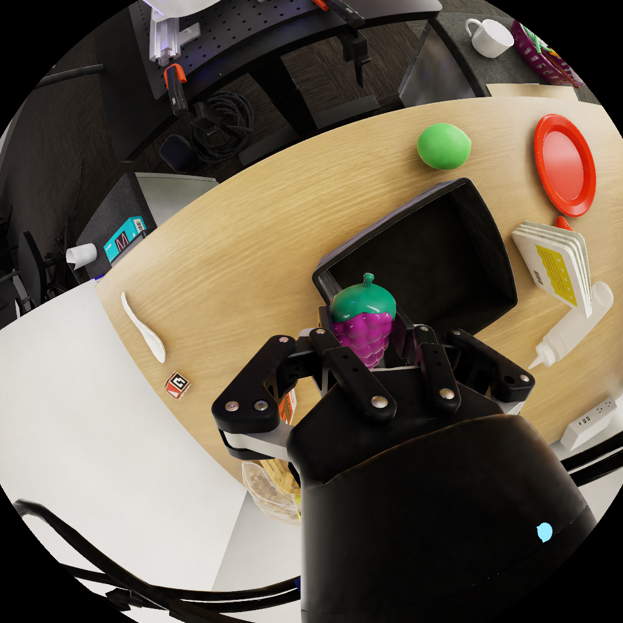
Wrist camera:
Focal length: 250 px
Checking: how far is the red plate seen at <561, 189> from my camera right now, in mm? around 166mm
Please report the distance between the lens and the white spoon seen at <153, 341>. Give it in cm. around 35.5cm
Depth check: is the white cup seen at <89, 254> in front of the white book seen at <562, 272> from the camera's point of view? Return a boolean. false
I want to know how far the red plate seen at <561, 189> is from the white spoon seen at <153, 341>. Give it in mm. around 649mm
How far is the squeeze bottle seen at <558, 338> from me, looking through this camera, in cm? around 21.6cm
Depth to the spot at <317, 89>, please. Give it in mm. around 729mm
